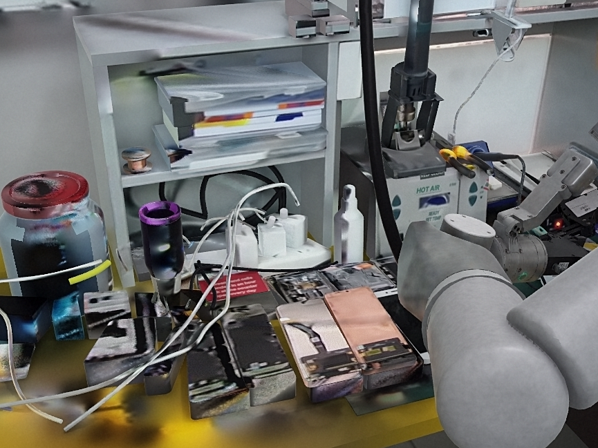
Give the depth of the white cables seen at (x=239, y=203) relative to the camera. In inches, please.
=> 41.5
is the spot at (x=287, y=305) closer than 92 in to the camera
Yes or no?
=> Yes.
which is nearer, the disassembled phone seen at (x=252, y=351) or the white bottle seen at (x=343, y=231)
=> disassembled phone
